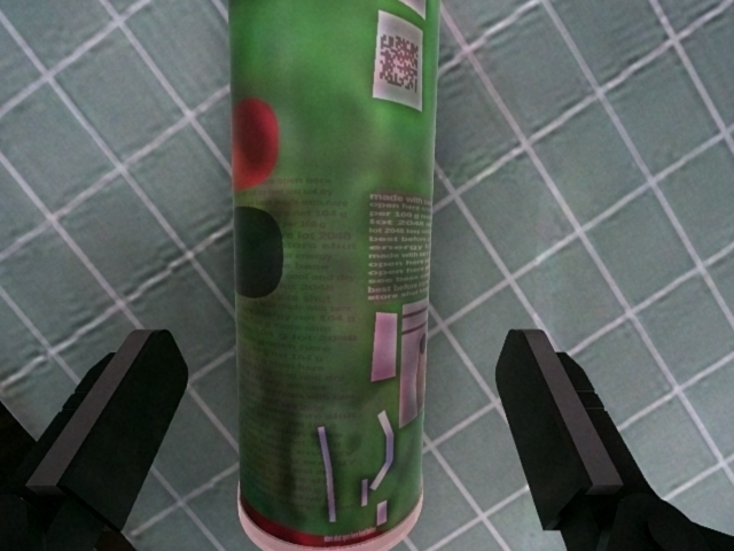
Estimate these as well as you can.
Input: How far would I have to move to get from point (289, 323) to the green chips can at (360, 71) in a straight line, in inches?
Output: Point (289, 323) and the green chips can at (360, 71) are 2.7 inches apart.
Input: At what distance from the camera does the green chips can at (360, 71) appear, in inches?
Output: From the lens, the green chips can at (360, 71) is about 3.7 inches away.
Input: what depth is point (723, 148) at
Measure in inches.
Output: The picture puts point (723, 148) at a depth of 6.5 inches.
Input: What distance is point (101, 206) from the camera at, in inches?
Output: The scene depth at point (101, 206) is 6.4 inches.
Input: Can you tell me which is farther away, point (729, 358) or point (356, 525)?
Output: Between point (729, 358) and point (356, 525), the object deeper in the scene is point (729, 358).
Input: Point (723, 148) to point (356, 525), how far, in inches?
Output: The Euclidean distance from point (723, 148) to point (356, 525) measures 8.6 inches.
